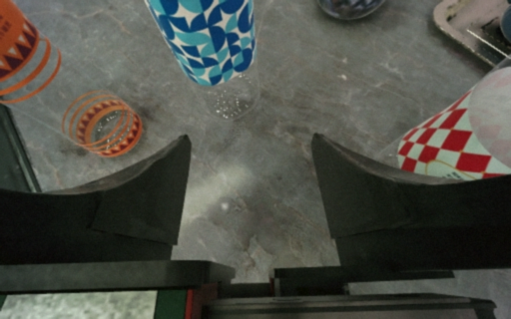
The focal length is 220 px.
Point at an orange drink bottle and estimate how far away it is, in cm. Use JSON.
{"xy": [26, 87], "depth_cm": 14.5}
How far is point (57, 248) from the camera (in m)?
0.05
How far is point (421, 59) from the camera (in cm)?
26.4
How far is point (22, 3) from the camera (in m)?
0.35
